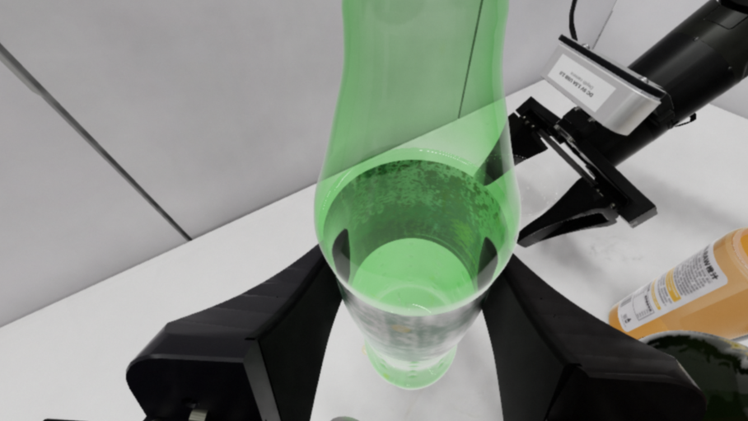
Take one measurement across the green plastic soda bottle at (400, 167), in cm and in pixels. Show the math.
Physical span ≈ 4.3 cm
Edge pixels: (321, 167), (514, 168)
Span in the image = sqrt((514 - 321)^2 + (168 - 167)^2) = 193 px
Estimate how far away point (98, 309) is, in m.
0.270
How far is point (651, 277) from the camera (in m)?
0.298
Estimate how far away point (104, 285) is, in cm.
28.5
